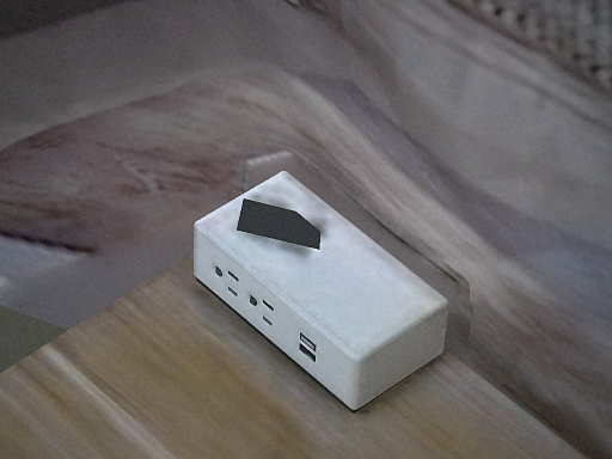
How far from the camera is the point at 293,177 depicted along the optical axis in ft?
4.63

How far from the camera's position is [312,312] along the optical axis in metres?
1.34

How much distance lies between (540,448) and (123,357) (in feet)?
0.79

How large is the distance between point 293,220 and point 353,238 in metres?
0.04

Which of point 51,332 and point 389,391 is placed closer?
point 389,391

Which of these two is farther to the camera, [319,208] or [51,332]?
[51,332]

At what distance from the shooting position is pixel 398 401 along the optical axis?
1.36 meters

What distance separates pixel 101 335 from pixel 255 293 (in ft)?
0.31

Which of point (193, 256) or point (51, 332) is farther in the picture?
point (51, 332)

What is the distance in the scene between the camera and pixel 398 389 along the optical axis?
4.468 ft

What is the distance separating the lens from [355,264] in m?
1.36

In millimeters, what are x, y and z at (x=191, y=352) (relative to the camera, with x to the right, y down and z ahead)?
(-65, 69, 1378)

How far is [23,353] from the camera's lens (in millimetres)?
2528

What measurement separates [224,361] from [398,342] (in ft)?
0.35

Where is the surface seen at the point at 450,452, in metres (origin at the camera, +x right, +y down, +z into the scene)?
(0.079, 0.122, 1.331)

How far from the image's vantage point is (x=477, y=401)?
1.36m

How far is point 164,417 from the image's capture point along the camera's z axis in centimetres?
134.4

